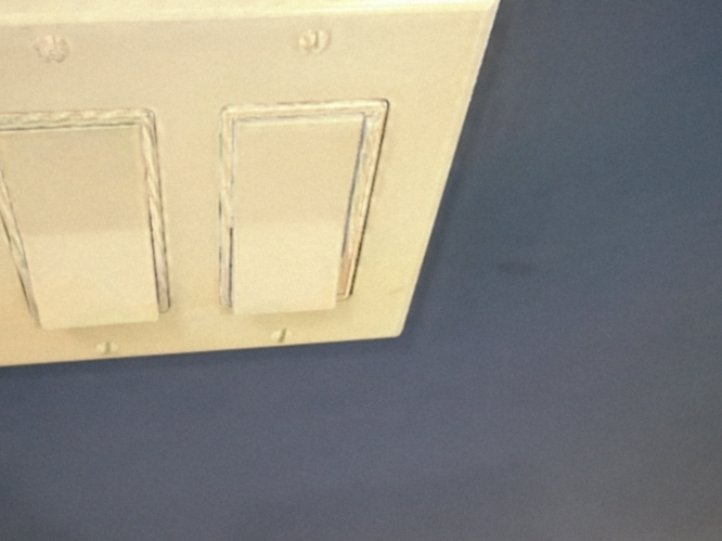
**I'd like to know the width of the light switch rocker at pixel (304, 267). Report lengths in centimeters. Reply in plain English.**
Around 2.5 cm across.

